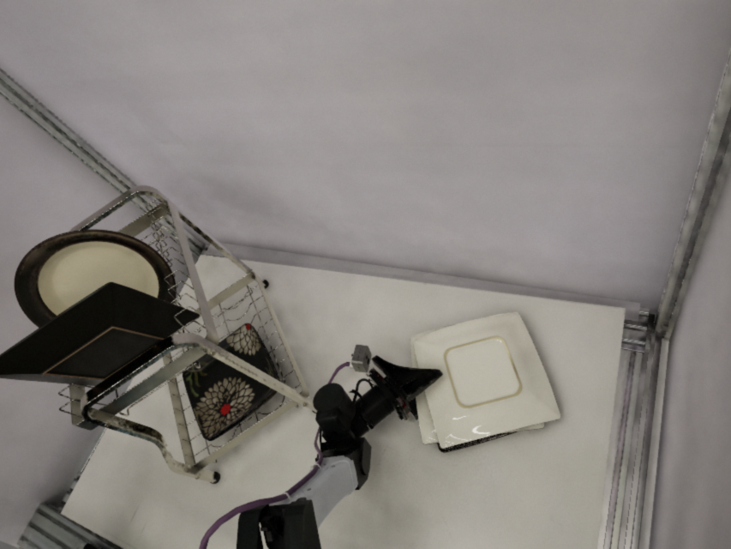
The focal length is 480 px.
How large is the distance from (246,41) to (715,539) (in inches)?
28.82

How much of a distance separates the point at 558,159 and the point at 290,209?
59.4 cm

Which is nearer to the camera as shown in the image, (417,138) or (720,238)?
(720,238)

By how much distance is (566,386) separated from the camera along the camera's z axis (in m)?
0.855

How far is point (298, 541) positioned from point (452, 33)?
0.602 m

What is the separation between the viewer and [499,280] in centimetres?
99.9

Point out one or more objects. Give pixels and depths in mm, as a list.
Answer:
- silver metal dish rack [78,404]: 781 mm
- white square plate [470,353]: 883 mm

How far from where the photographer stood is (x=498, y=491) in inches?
32.01

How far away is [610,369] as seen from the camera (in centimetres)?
84.2

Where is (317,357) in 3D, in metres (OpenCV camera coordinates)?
(-0.106, 0.185, 1.084)

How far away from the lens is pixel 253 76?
0.716m

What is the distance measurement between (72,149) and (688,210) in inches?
46.77

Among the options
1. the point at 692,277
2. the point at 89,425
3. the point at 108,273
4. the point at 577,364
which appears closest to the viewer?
the point at 692,277

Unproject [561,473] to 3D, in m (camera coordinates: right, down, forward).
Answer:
(0.327, 0.330, 0.791)

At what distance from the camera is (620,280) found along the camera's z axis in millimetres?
840

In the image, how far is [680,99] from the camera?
49.9cm

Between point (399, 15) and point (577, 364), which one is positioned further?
point (577, 364)

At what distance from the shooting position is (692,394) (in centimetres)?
54.3
